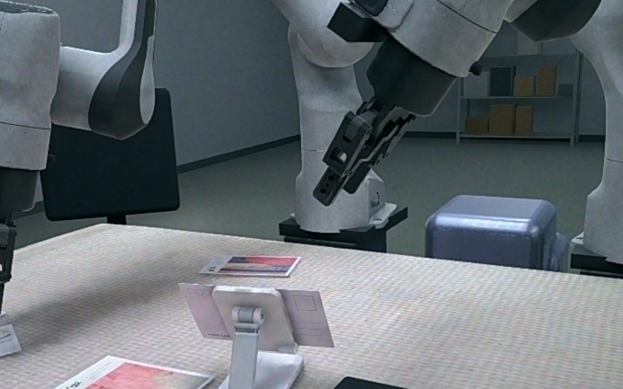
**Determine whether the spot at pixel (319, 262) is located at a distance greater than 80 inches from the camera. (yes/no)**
no

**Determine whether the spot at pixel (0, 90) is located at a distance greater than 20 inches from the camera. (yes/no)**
yes

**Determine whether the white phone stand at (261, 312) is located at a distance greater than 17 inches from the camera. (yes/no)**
yes

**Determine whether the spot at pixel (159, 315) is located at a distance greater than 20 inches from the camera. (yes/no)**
yes

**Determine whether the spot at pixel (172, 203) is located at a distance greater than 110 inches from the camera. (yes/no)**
no

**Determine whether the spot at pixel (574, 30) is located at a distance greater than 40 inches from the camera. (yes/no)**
no

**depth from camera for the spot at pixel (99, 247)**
about 45.5 inches

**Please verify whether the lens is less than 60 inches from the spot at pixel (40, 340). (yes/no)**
yes

